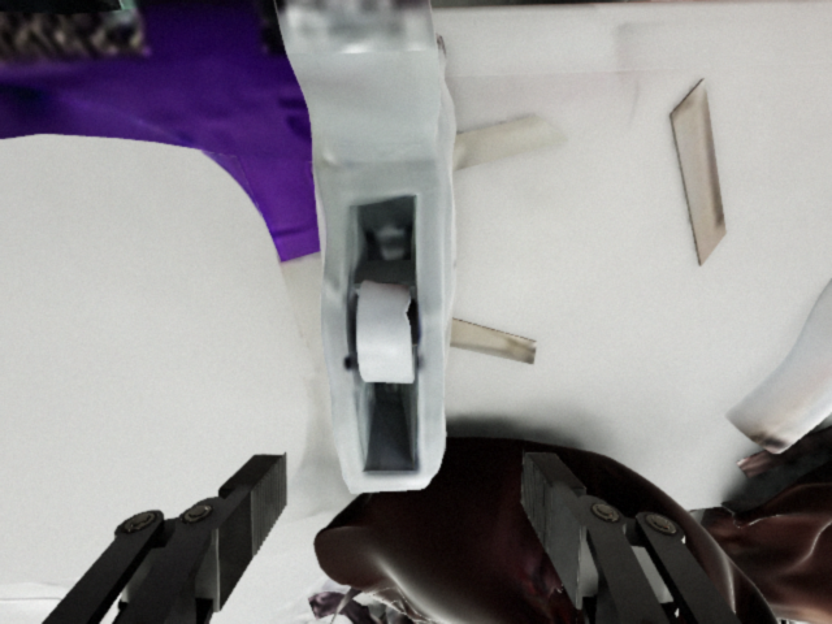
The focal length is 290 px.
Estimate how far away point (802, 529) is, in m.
0.279
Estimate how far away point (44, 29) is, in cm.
13.9
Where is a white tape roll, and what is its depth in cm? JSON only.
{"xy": [390, 362], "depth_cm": 12.3}
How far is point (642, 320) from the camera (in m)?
0.228
